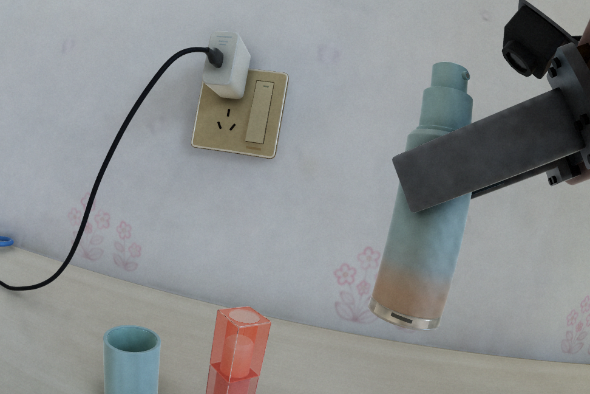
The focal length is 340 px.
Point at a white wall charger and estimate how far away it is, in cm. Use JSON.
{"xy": [229, 86], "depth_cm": 27.2}
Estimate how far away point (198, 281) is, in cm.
36.8
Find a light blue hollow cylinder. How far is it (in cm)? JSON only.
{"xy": [136, 349], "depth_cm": 19.1}
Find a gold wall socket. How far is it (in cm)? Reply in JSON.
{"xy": [250, 113], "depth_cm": 31.5}
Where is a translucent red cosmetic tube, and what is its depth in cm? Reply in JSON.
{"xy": [237, 342], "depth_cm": 15.7}
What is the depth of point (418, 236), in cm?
12.4
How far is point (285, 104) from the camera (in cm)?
32.2
